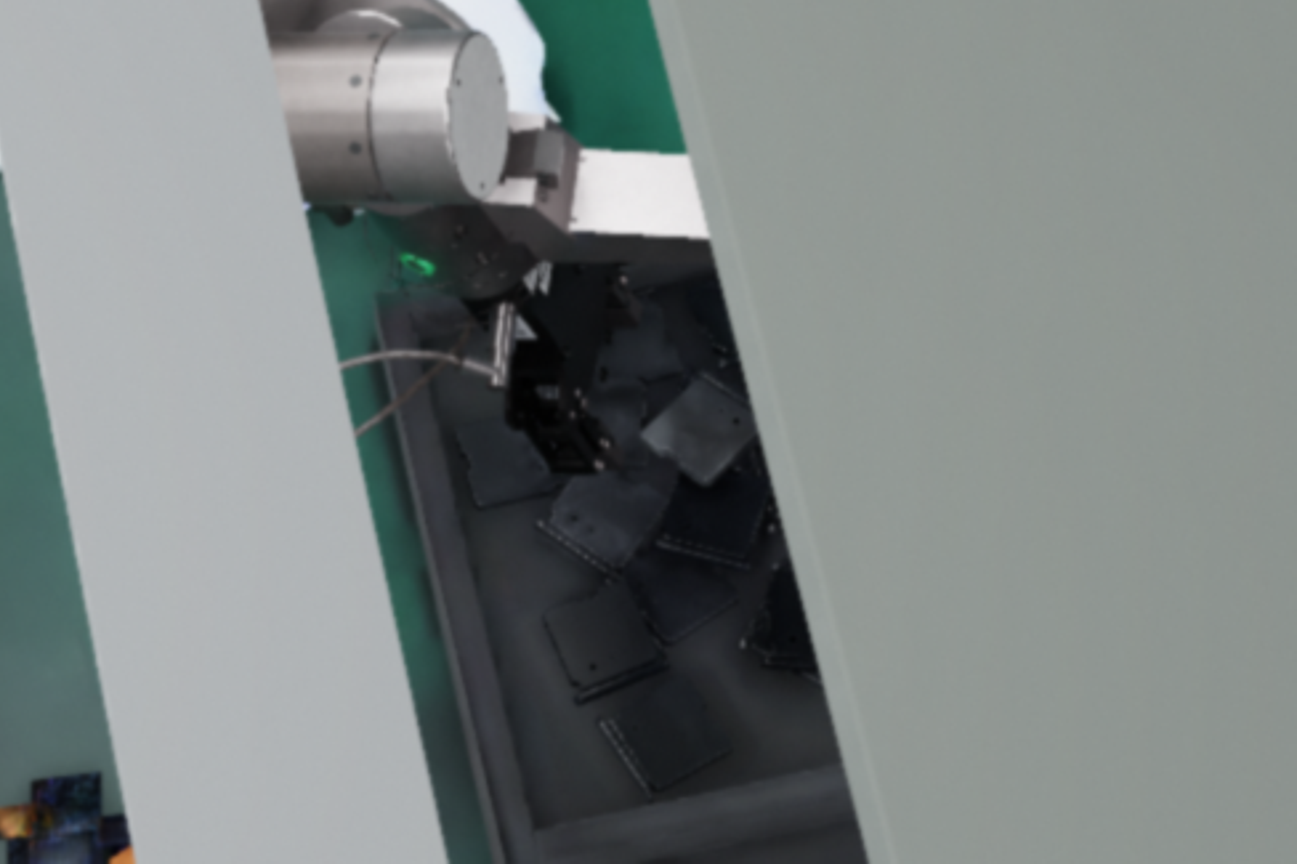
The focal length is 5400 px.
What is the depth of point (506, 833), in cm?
209.0
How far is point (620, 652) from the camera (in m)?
2.14
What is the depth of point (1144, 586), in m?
1.24
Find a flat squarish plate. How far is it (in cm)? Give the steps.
Position in the image: (583, 644)
Edge pixels: (586, 598), (623, 687)
Size in pixels = sqrt((623 - 586)**2 + (687 - 598)**2) = 96 px
Real size ~ 4.0 cm
Distance from the camera = focal length * real size / size in pixels = 5400 * 4.0 / 96 = 225.0 cm
